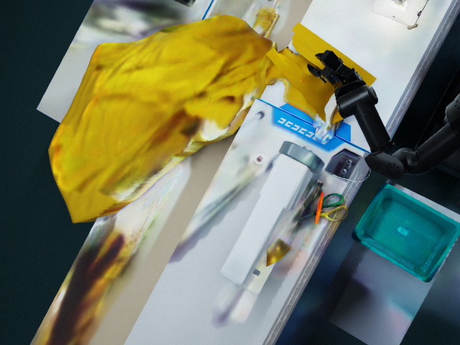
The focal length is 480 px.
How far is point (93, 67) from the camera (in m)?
2.114
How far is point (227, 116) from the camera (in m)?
1.992
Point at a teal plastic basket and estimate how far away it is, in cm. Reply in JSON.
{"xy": [418, 238], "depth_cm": 205.2}
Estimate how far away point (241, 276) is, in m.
1.689
